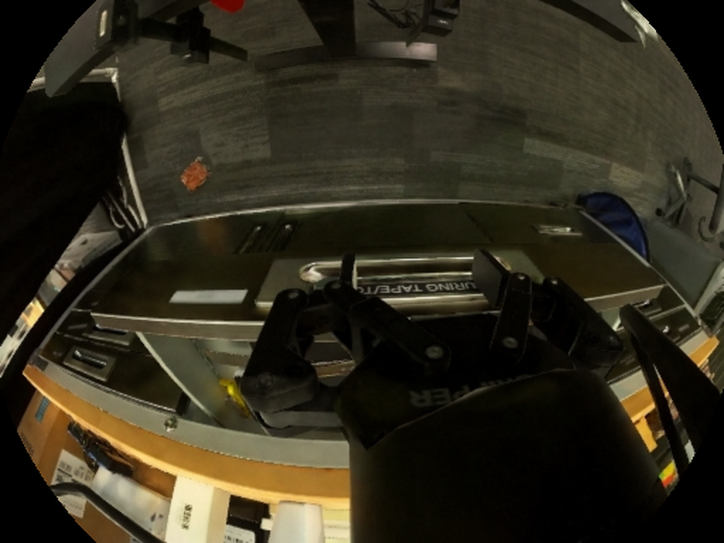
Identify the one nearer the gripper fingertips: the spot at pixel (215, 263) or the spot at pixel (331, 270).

the spot at pixel (331, 270)

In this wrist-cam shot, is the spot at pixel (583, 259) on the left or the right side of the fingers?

right

